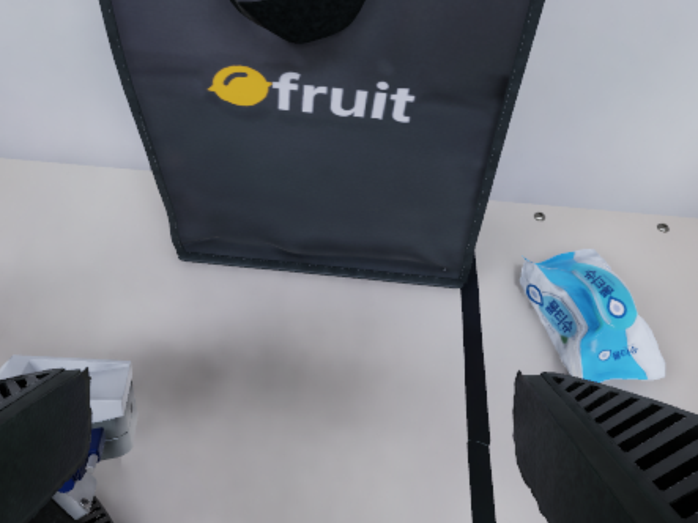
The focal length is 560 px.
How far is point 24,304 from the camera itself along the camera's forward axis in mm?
528

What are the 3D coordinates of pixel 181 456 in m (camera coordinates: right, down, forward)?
(-0.129, 0.150, 0.440)

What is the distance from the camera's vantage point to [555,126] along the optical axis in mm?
556

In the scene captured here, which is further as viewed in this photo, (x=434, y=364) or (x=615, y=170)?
(x=615, y=170)

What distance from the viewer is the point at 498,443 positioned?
452 mm

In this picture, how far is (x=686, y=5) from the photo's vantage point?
454 mm

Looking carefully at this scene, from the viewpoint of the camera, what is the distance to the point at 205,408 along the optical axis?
46.5cm

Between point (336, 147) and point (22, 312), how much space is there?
33.1 cm

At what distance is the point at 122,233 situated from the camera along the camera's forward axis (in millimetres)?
590

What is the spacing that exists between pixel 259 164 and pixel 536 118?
0.286 m

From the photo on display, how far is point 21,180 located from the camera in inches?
25.15

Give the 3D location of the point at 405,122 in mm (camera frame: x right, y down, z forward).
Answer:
(43, -105, 414)

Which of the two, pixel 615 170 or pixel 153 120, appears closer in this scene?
pixel 153 120

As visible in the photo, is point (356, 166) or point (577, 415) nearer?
point (577, 415)

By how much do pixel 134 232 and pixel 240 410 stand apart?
0.789ft

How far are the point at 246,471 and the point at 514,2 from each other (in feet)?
1.247

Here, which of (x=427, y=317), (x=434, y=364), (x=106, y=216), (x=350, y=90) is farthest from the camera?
(x=106, y=216)

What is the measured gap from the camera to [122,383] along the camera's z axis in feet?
0.966

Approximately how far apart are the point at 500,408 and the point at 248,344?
0.745ft

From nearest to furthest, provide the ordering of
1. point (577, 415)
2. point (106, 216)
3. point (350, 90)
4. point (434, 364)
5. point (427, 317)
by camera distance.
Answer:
point (577, 415)
point (350, 90)
point (434, 364)
point (427, 317)
point (106, 216)

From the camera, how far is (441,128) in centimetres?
41.5

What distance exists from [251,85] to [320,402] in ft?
0.853

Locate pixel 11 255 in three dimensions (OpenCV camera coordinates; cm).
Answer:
(-33.6, -0.6, 56.6)
